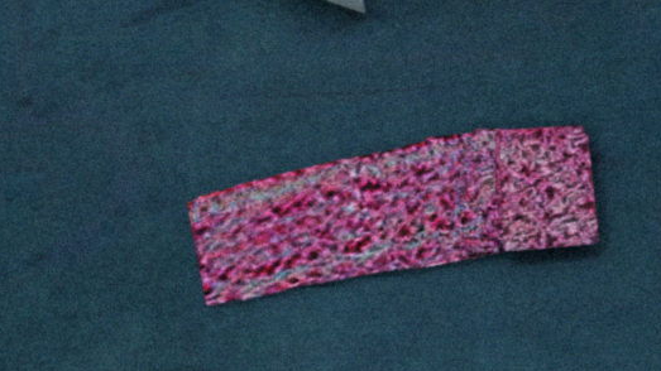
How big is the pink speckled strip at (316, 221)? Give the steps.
Real size: about 6.9 cm
Edge pixels: (278, 224), (384, 217)
Apparent size = sqrt((384 - 278)^2 + (224 - 217)^2) = 106 px
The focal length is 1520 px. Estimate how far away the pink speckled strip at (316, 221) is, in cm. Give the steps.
Depth = focal length * real size / apparent size = 1520 * 6.9 / 106 = 98.9 cm
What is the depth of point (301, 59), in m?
1.059
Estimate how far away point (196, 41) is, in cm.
108.8
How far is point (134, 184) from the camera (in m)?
1.016
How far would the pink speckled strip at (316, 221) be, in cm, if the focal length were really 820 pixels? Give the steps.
Depth = focal length * real size / apparent size = 820 * 6.9 / 106 = 53.4 cm
